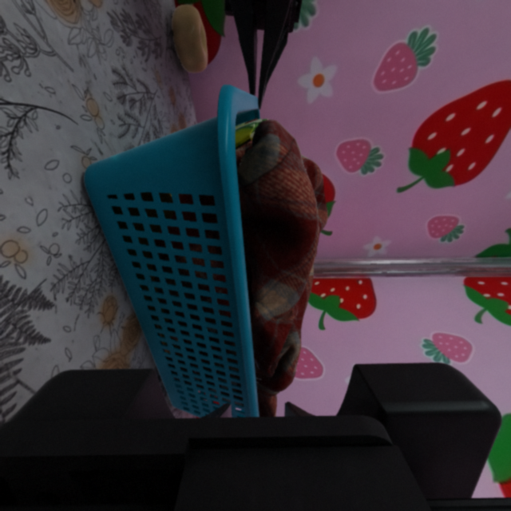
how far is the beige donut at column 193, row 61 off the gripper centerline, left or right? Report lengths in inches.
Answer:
3.3 inches left
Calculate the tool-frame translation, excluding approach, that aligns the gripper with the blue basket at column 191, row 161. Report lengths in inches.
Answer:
1.4 inches left, 5.2 inches up
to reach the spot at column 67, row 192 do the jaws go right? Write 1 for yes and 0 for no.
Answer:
0
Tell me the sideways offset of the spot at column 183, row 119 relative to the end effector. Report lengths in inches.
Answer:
4.0 inches left
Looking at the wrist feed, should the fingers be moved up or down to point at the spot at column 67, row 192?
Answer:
up
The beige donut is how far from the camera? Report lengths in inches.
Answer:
13.2 inches
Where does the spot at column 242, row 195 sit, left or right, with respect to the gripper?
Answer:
left
